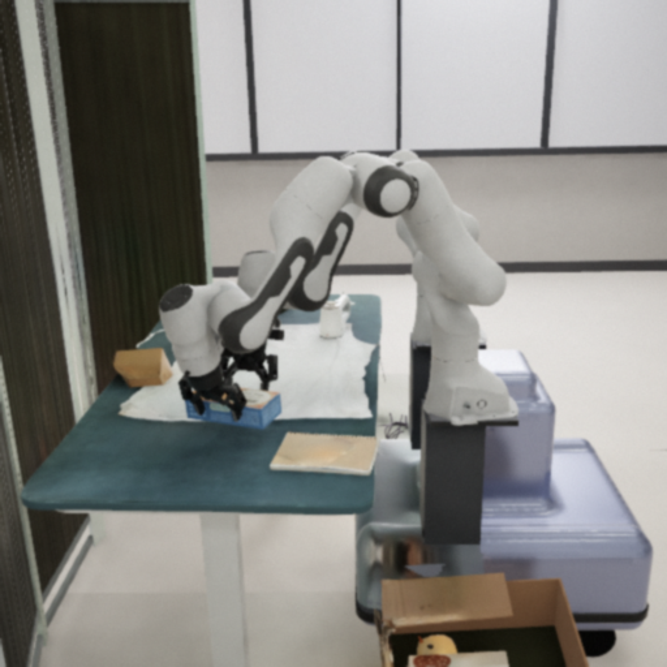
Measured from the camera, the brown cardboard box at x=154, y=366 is 2.15m away.
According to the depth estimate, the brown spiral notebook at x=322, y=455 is 1.73m from the camera.
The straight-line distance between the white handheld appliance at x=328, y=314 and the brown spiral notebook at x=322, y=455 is 0.76m.
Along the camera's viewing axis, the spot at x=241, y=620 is 1.86m out.
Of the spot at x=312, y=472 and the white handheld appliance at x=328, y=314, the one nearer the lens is the spot at x=312, y=472.
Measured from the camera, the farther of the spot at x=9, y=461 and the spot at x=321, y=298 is the spot at x=9, y=461.
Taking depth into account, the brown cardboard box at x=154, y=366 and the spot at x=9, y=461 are 0.44m apart.
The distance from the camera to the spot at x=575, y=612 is 2.08m.
